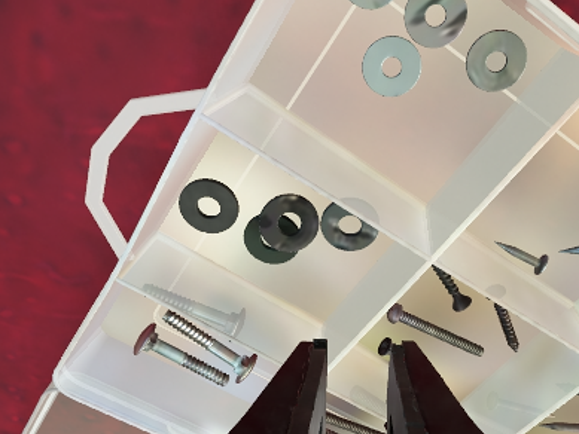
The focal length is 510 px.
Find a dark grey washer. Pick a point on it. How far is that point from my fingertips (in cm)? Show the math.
Where the fingertips would meet: pixel (357, 367), depth ≈ 9.9 cm
Dark grey washer: pixel (267, 229), depth ≈ 13.8 cm
Forward = object depth − fingertip depth = 13.8 − 9.9 = 3.9 cm
Right of the fingertips ≈ -2.4 cm
Down from the fingertips ≈ -2.7 cm
Total distance = √(forward² + right² + down²) = √(3.9² + (-2.4)² + (-2.7)²) = 5.3 cm
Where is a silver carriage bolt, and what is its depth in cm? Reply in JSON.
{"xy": [149, 339], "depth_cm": 15.4}
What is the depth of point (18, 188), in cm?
14.4
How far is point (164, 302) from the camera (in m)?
0.127
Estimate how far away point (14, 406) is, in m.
0.189
